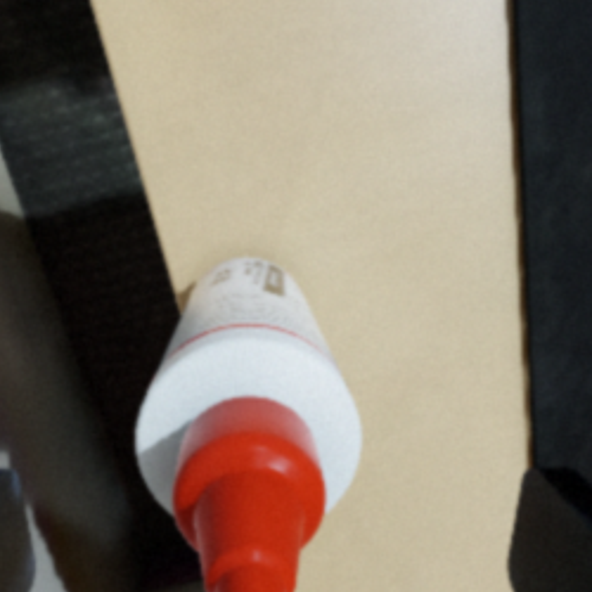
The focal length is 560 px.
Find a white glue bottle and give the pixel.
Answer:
(282, 356)

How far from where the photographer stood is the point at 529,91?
0.186 m

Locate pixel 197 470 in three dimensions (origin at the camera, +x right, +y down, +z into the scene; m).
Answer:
(-0.014, 0.025, 0.075)

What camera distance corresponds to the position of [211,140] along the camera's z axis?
183mm

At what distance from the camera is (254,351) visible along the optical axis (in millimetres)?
93

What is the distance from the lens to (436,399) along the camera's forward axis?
0.682 ft

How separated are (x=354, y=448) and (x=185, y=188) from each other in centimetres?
11.6

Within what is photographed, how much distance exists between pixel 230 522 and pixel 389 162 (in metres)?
0.147

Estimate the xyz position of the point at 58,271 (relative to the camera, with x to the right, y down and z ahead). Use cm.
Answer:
(-40.0, -3.6, 92.9)

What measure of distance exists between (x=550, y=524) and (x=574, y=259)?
0.142 metres

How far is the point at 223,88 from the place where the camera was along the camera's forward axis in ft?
0.594

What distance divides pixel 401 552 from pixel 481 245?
0.126 metres

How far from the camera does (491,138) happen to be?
19.1cm

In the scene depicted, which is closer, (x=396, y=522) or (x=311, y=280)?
(x=311, y=280)

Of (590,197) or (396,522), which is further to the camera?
(396,522)

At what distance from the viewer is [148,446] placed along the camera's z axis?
95mm

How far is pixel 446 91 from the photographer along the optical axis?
7.38 inches
